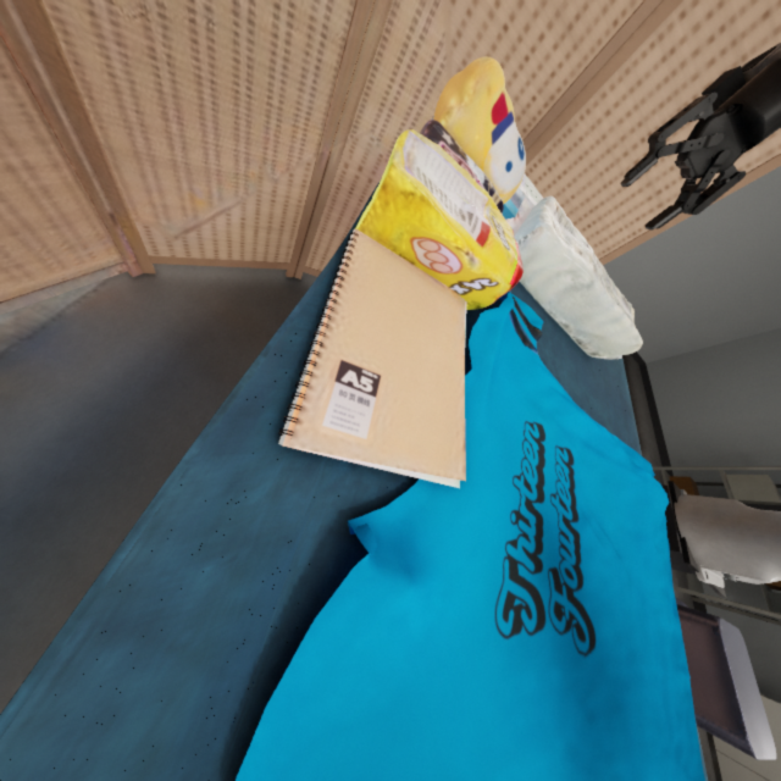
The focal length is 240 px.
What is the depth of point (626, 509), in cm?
37.5
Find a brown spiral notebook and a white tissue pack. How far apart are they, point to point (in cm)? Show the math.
Brown spiral notebook: pixel (411, 376), depth ≈ 21.2 cm
White tissue pack: pixel (569, 288), depth ≈ 40.8 cm
Gap in the image plane ≈ 32.8 cm
Depth gap = 40.8 - 21.2 = 19.6 cm
Straight-line distance = √(gap in the image plane² + depth gap²) = √(32.8² + 19.6²) = 38.2 cm
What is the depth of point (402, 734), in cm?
14.1
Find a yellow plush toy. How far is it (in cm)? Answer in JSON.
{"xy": [482, 126], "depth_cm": 29.8}
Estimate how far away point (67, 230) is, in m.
0.572
